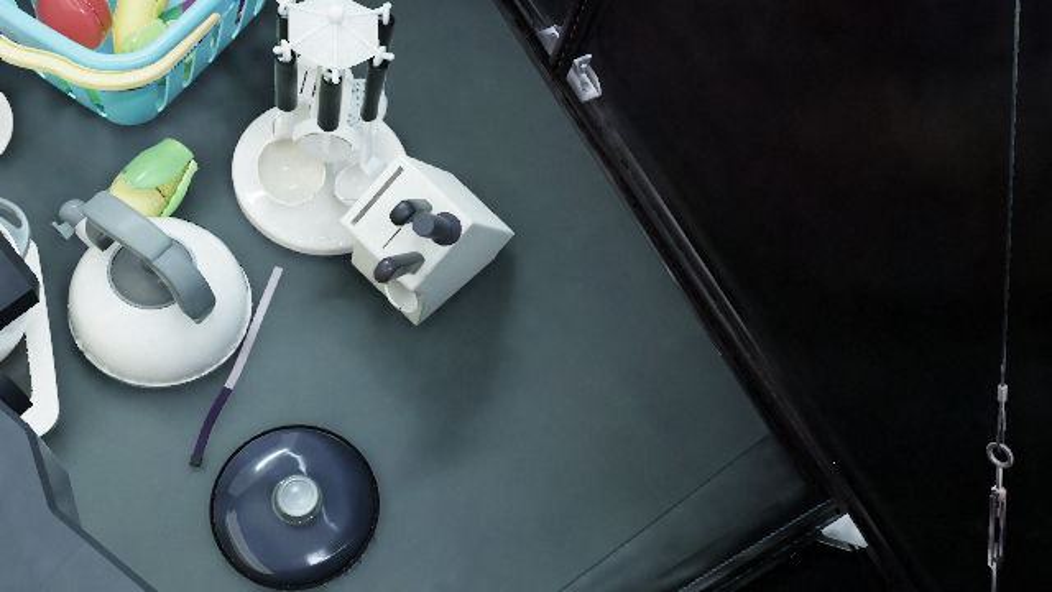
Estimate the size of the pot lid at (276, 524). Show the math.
Real span ≈ 11.5 cm
Edges: (233, 568), (354, 447)
Apparent span = sqrt((354 - 233)^2 + (568 - 447)^2) = 171 px
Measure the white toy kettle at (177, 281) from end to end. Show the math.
Real span ≈ 11.9 cm
Edges: (67, 302), (242, 270)
Apparent span = sqrt((242 - 67)^2 + (302 - 270)^2) = 178 px
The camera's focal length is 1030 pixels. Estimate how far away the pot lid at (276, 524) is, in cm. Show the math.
Distance = focal length * real span / apparent span = 1030 * 11.5 / 171 = 69.3 cm
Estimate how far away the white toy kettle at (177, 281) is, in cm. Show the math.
Distance = focal length * real span / apparent span = 1030 * 11.9 / 178 = 68.9 cm
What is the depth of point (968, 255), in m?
0.61
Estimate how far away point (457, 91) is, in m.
0.89
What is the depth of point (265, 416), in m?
0.74
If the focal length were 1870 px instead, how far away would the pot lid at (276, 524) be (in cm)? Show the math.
Distance = focal length * real span / apparent span = 1870 * 11.5 / 171 = 125.8 cm
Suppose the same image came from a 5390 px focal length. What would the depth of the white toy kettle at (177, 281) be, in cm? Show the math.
Distance = focal length * real span / apparent span = 5390 * 11.9 / 178 = 360.3 cm
